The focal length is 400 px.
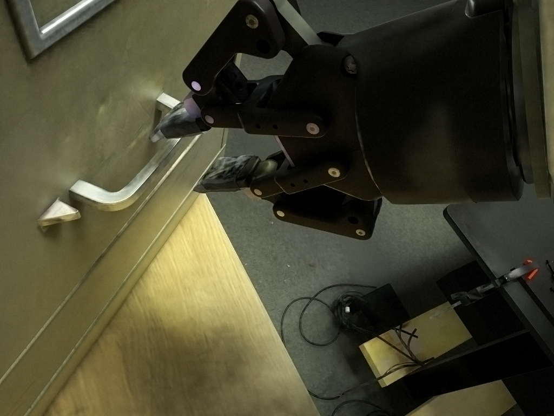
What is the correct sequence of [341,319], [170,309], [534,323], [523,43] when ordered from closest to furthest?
[523,43] < [170,309] < [534,323] < [341,319]

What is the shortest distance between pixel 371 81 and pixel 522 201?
90.4 cm

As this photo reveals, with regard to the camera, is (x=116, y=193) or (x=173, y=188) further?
(x=173, y=188)

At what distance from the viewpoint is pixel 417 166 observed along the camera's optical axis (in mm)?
135

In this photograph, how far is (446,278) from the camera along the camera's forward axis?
1335 millimetres

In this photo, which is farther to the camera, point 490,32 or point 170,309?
point 170,309

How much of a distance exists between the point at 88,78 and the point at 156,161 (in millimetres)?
64

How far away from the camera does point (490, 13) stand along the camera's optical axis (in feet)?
0.387

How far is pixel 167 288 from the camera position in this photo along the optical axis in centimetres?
43.0

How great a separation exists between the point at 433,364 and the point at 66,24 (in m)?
1.201

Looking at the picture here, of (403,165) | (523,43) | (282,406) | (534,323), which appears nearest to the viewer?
(523,43)

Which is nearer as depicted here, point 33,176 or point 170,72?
point 33,176

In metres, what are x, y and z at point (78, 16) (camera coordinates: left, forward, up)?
(0.081, 0.163, 0.079)

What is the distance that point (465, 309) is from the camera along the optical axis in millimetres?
1297

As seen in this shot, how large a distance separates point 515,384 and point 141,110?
4.524 ft

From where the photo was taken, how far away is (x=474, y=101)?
0.117 m

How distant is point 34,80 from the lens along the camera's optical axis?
0.524ft

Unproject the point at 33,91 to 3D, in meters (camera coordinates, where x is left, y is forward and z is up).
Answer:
(0.100, 0.162, 0.047)

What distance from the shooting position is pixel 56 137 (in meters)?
0.189

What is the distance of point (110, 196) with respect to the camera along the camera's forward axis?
22.3 centimetres

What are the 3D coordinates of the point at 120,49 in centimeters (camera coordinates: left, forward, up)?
(8.1, 20.5, 8.2)

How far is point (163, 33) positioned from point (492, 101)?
194 mm

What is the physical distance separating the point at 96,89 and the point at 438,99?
0.164 meters
